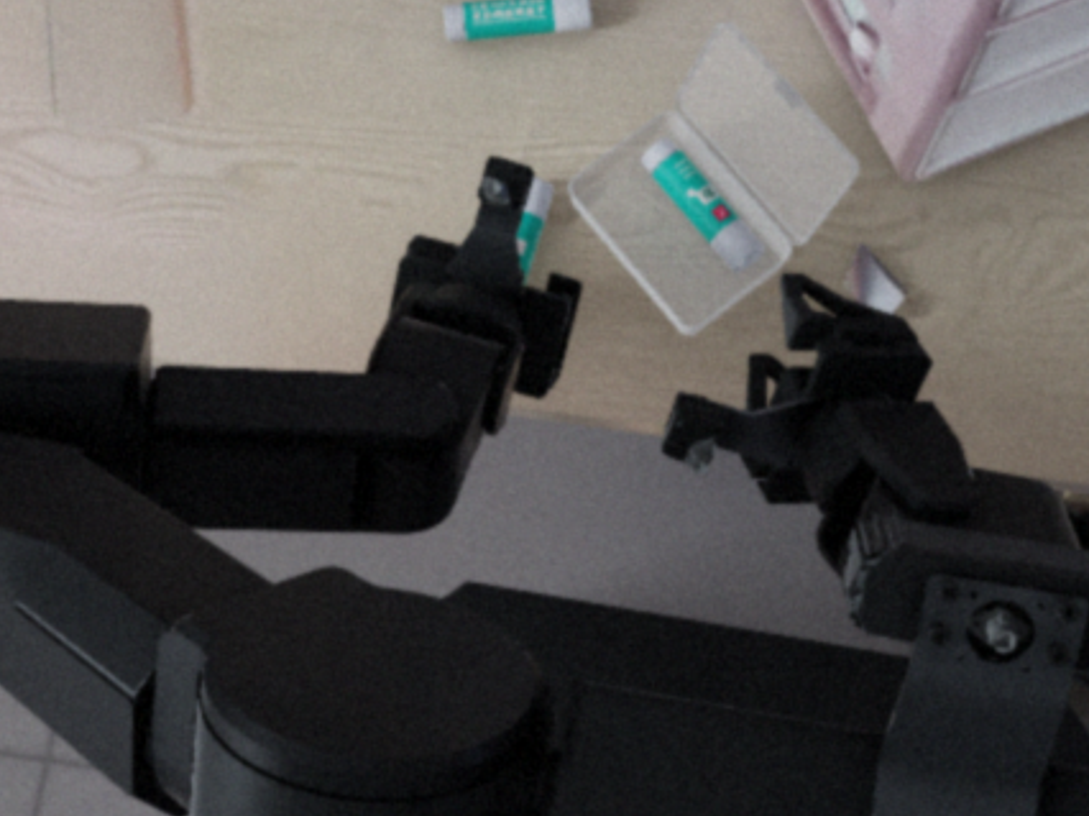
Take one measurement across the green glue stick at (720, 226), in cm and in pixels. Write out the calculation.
True span ≈ 7.1 cm
Opposite edges: (680, 178), (752, 263)
Apparent span = √((752 − 680)² + (263 − 178)²) = 111 px
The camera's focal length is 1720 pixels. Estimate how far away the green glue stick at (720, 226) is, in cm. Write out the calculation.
Distance = focal length × true span / apparent span = 1720 × 7.1 / 111 = 110.0 cm
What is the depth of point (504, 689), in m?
0.60
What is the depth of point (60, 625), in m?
0.67
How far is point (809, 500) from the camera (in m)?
0.93
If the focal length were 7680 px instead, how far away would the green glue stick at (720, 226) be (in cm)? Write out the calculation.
Distance = focal length × true span / apparent span = 7680 × 7.1 / 111 = 491.2 cm
